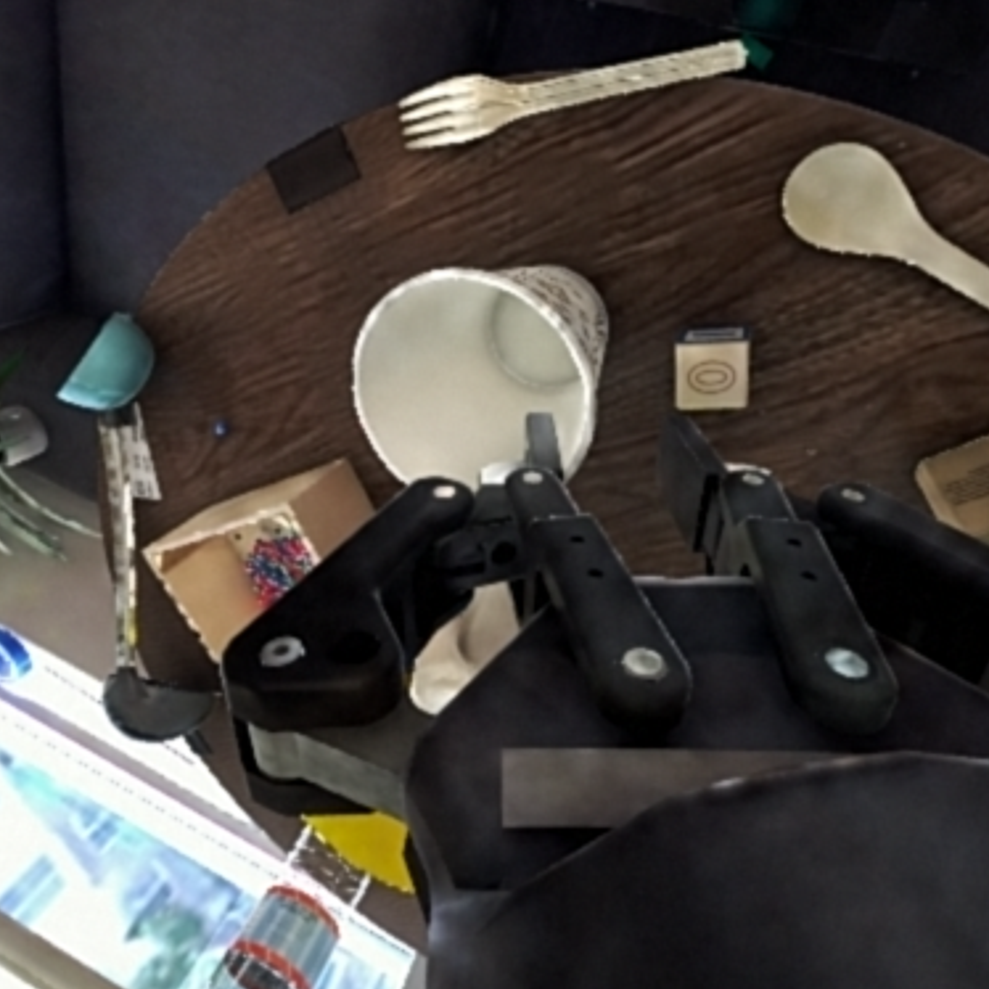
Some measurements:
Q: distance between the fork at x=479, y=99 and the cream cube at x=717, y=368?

~6.1 inches

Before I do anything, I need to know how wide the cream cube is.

~1.1 inches

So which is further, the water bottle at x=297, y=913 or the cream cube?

the water bottle

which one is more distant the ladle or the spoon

the ladle

